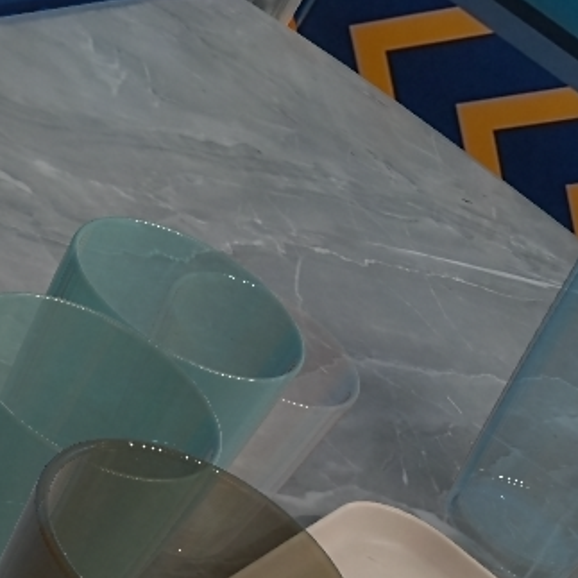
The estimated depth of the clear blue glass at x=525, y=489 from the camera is 85.5cm.
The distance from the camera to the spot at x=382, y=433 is 91.9cm.
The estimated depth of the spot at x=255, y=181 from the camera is 106.6cm.
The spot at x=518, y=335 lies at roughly 107.6cm from the camera.
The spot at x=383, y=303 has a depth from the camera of 102.6cm.
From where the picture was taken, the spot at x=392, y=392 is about 95.5cm away.
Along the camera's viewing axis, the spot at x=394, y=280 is 105.4cm out.
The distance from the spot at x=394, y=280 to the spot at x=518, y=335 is 7.0cm.
